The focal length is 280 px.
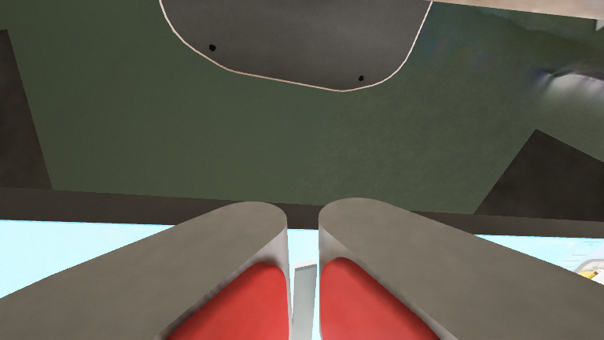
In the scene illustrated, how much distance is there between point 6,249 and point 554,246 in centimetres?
31.8

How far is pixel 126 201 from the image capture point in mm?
130

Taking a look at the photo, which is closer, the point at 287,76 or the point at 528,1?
the point at 528,1

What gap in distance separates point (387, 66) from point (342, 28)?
0.131 metres

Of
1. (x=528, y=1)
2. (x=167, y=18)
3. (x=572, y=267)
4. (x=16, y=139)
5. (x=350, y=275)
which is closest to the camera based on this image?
(x=350, y=275)

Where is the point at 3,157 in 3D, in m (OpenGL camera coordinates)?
(-0.714, 0.029, -0.665)

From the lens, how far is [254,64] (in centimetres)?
54.1

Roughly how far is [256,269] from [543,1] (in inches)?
5.41

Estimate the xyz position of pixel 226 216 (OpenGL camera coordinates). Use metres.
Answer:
(-0.017, -0.010, -0.063)

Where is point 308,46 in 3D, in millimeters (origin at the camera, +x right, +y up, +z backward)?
(13, 240, -542)

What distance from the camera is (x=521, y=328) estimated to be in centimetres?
3.5

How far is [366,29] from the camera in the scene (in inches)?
21.45

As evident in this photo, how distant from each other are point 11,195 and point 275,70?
49.0 cm

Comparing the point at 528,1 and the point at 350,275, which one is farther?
the point at 528,1

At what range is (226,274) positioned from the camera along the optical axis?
45 millimetres

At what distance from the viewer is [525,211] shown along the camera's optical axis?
1.140m

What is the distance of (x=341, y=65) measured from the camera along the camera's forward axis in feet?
1.888

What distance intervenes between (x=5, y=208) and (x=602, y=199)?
1.375 m

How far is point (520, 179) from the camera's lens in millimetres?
1172

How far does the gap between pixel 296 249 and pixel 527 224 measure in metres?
0.174

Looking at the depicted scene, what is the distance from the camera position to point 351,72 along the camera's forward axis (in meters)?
0.587

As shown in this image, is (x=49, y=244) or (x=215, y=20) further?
(x=215, y=20)

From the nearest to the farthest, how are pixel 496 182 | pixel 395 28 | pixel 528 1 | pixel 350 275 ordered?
pixel 350 275 < pixel 528 1 < pixel 395 28 < pixel 496 182
